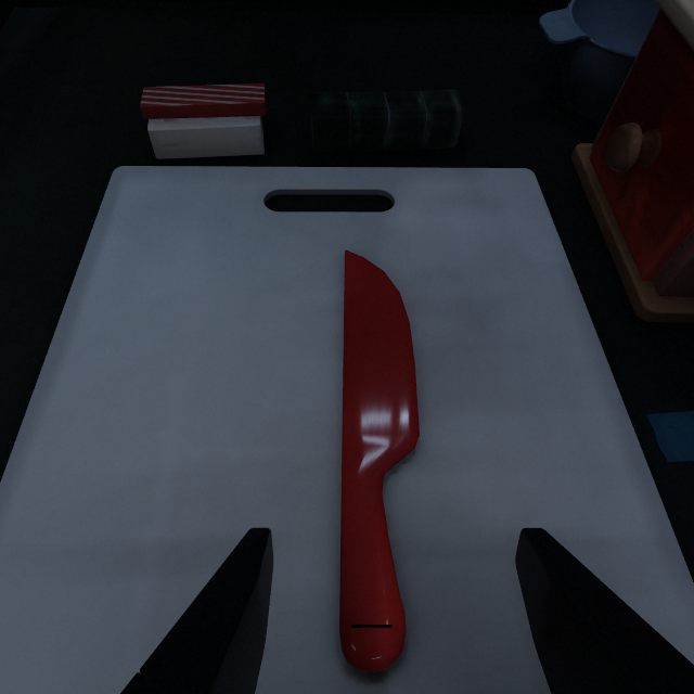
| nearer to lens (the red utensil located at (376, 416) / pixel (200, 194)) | The red utensil located at (376, 416). |
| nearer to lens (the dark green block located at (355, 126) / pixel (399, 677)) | Pixel (399, 677). |
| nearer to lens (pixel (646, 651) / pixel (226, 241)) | Pixel (646, 651). |
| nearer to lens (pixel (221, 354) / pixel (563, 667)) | Pixel (563, 667). |
